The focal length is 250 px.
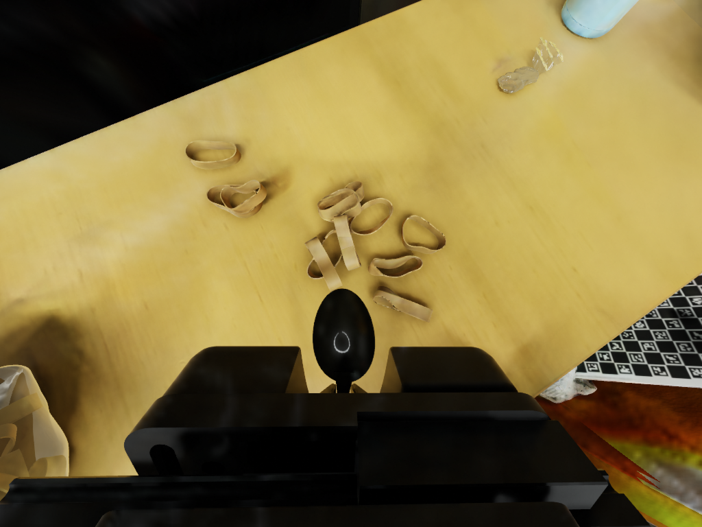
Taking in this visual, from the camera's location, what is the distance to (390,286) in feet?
0.807

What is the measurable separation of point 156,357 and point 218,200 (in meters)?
0.157

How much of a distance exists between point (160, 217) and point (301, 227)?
0.141 m

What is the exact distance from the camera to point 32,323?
223mm

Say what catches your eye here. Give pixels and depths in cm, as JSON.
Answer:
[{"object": "oval rubber band", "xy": [366, 232], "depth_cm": 24.9}, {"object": "black spoon", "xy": [341, 310], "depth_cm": 14.0}, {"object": "flattened rubber band", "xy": [317, 256], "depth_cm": 23.0}, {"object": "brown rubber band", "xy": [195, 144], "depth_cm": 25.7}]

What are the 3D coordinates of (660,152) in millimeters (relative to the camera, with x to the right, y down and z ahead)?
(367, -131, 295)

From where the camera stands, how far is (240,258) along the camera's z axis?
244 mm

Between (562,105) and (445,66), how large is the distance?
0.490 ft

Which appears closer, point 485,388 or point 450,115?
point 485,388

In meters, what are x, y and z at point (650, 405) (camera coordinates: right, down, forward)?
(0.519, 0.246, 0.431)

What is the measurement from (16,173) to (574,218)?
0.585m

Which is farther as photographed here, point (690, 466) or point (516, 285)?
point (690, 466)

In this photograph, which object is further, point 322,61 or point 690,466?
point 690,466

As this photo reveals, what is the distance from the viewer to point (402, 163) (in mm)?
275

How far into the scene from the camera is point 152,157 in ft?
0.859

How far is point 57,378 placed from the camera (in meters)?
0.215

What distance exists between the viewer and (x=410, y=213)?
0.263 m

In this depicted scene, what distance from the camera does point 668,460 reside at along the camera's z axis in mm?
349
